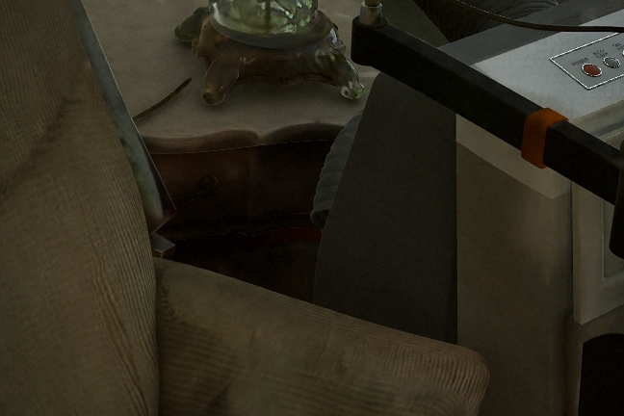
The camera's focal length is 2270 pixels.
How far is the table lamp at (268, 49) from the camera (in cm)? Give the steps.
Real span ≈ 16.9 cm
Opposite edges: (192, 53), (345, 46)
Apparent span = √((345 − 192)² + (53 − 46)²) = 153 px
Distance = focal length × real span / apparent span = 2270 × 16.9 / 153 = 250.7 cm
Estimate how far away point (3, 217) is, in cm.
191.2
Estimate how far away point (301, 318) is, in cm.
200.2
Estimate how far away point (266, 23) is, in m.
2.400
